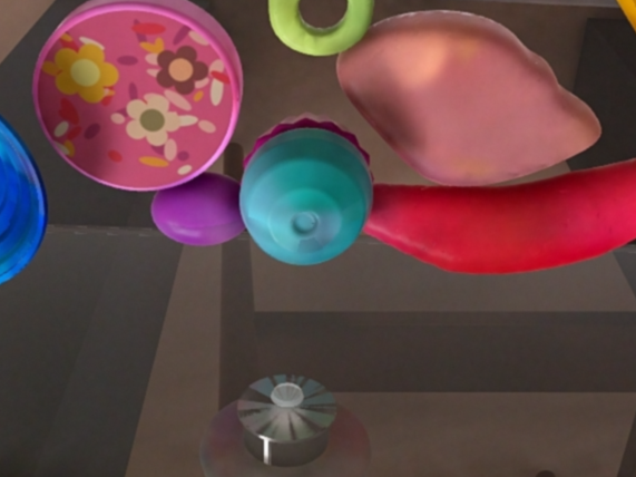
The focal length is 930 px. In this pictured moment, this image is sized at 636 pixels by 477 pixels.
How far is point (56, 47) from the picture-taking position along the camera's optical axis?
20.9 centimetres

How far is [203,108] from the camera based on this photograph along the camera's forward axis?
8.52 inches

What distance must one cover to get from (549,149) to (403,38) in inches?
1.76

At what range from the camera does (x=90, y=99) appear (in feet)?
0.707

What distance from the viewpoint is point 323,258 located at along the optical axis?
21.7cm

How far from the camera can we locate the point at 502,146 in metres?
0.221

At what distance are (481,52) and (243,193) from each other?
6.3 cm

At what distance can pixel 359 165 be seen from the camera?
211 mm

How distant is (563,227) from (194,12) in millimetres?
101

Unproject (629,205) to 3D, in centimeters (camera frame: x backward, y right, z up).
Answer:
(-22.2, 7.5, 0.8)

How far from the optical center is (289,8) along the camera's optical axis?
8.34 inches

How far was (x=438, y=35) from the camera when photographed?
0.686 feet

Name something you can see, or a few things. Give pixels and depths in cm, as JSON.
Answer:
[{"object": "pink round flower-patterned toy", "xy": [155, 119], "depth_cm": 21.8}, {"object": "red toy chilli", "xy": [507, 217], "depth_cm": 22.5}, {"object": "pinkish-brown toy food", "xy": [434, 91], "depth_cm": 21.4}]

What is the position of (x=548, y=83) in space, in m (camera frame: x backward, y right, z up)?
(-0.214, 0.053, 0.036)
